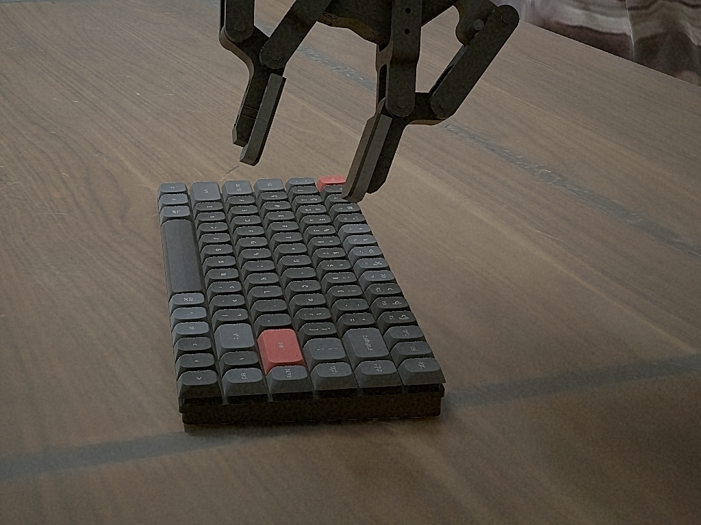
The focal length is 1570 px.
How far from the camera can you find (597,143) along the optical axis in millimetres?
1138

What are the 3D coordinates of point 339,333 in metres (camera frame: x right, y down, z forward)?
(-0.005, 0.033, 0.737)

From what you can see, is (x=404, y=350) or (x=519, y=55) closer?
(x=404, y=350)

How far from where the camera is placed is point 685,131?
117.9cm

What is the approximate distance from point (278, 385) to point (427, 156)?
449mm

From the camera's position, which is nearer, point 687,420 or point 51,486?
point 51,486

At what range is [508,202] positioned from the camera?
0.992 metres

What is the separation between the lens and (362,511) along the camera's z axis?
0.599 meters

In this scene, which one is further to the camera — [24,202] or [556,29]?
[556,29]

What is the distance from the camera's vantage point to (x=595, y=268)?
87.5 centimetres

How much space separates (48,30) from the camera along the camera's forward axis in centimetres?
146.6

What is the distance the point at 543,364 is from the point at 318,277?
133 millimetres

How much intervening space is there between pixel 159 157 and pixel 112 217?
13.5 cm

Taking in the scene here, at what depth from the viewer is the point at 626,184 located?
1039 mm

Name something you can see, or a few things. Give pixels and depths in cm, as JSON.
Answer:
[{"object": "black keyboard", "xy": [333, 342], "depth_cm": 70.4}]

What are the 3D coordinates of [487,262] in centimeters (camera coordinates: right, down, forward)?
(7.6, 0.0, 87.9)

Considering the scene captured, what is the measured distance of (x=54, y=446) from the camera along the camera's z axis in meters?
0.643

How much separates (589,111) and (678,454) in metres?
0.609
